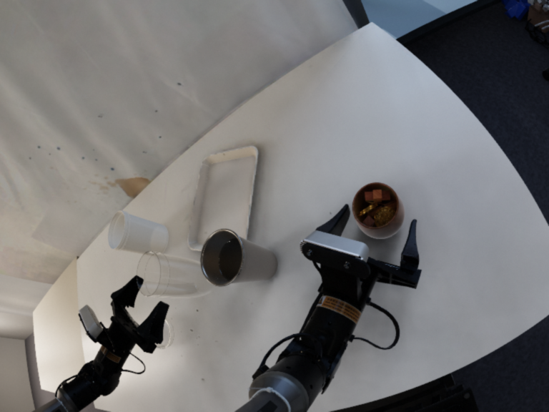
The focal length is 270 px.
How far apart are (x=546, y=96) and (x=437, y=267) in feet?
4.463

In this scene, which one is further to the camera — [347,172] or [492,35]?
[492,35]

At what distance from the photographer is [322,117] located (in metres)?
0.523

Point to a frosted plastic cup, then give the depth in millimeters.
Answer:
[121,225], 628 millimeters

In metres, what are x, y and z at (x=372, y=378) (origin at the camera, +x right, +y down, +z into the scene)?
(0.154, 0.271, 0.338)

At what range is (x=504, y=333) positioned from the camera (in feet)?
0.831

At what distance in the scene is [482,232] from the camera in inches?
12.39

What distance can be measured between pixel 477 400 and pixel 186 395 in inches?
43.10

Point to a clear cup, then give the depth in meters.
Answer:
(161,270), 0.421 meters

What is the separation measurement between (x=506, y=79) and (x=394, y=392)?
4.920 feet

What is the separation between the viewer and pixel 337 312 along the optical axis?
11.13 inches

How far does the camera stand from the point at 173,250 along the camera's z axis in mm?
648

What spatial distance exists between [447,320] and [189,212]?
604 mm

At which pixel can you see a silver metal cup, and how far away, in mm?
[219, 260], 444 mm

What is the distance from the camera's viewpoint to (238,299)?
50.7cm

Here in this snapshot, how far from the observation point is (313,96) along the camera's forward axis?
0.551 m

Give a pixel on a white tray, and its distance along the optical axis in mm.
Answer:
(212, 203), 612 mm

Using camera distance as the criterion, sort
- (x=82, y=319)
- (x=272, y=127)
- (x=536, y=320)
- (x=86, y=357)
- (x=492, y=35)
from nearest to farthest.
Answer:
(x=536, y=320)
(x=82, y=319)
(x=272, y=127)
(x=86, y=357)
(x=492, y=35)

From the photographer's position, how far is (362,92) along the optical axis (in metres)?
0.490

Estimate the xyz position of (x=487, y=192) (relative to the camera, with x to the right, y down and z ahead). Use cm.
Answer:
(33.3, -2.2, 32.4)

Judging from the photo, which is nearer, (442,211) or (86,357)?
(442,211)
